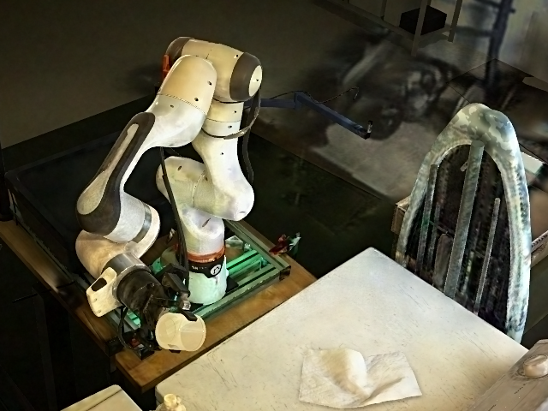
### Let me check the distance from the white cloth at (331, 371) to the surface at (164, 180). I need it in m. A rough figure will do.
0.6

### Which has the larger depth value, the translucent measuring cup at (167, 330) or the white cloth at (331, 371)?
white cloth

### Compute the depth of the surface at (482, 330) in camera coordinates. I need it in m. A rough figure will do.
1.9

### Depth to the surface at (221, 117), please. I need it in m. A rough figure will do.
1.8

